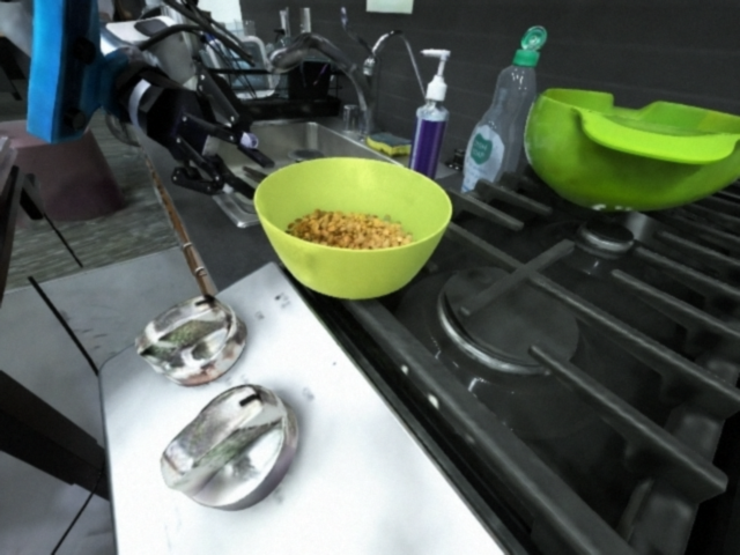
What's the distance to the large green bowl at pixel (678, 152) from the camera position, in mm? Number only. 187
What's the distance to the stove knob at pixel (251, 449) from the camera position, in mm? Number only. 126
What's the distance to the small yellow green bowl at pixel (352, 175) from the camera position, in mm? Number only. 227
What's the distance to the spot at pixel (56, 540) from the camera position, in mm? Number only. 754
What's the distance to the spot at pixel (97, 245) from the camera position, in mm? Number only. 1684
